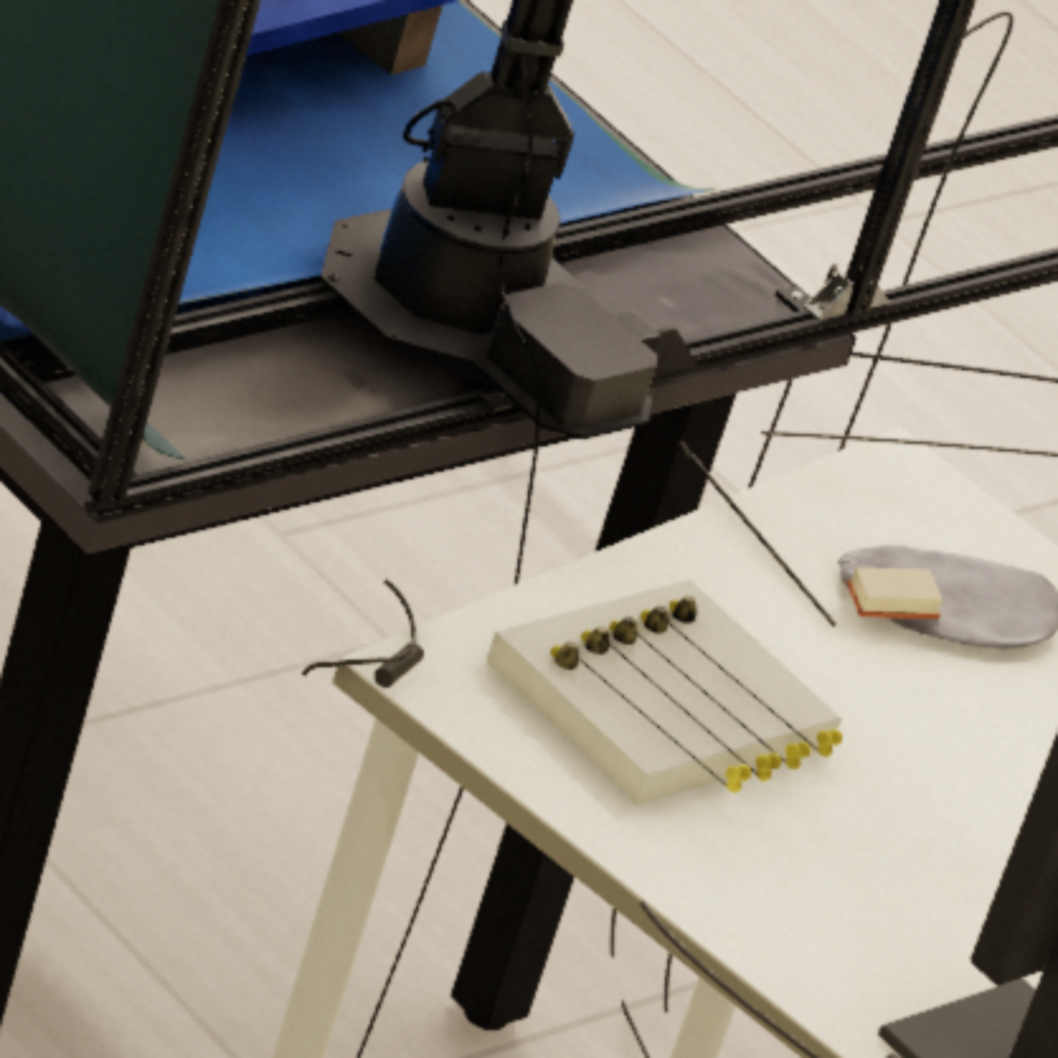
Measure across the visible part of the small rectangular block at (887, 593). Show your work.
True size ≈ 6.7 cm
Edge pixels: (850, 593), (941, 593)
Size in the image = 941 - 850 = 91 px
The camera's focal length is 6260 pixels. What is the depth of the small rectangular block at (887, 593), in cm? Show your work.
Depth = focal length * true size / size in the image = 6260 * 6.7 / 91 = 460.9 cm
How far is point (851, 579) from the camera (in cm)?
465.3
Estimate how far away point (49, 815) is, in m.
4.715
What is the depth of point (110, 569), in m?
4.581
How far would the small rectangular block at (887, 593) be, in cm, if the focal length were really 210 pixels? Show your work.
Depth = focal length * true size / size in the image = 210 * 6.7 / 91 = 15.5 cm
